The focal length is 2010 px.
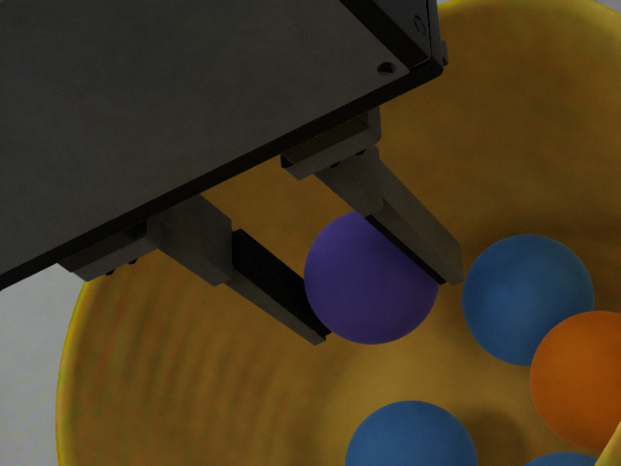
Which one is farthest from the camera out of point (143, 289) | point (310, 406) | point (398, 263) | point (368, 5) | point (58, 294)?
point (58, 294)

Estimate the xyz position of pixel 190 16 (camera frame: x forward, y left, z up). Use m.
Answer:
(0.464, 0.028, 0.050)

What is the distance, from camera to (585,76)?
1.856ft

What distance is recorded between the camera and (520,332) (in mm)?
587

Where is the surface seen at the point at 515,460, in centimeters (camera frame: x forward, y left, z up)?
(60.3, -6.1, -6.8)

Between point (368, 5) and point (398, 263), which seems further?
point (398, 263)

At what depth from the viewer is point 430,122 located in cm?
61.3

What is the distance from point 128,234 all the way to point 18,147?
0.156ft

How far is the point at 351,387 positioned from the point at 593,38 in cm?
16.6

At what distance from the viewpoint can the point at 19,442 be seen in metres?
0.751

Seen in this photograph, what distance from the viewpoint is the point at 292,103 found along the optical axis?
1.604 feet

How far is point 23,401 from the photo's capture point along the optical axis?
29.99 inches

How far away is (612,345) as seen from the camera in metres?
0.557

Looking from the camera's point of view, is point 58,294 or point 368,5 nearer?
point 368,5

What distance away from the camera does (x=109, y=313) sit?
0.604 metres

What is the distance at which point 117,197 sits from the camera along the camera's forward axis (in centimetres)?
51.5

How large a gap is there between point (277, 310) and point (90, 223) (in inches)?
3.14

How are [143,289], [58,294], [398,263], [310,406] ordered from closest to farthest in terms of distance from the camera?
1. [398,263]
2. [143,289]
3. [310,406]
4. [58,294]

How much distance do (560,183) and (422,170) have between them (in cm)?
4.3

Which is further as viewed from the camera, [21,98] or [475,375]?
[475,375]

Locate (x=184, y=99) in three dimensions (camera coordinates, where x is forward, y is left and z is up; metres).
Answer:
(0.487, 0.030, 0.032)

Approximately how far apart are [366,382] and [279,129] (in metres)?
0.176

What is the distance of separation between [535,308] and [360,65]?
0.133 m
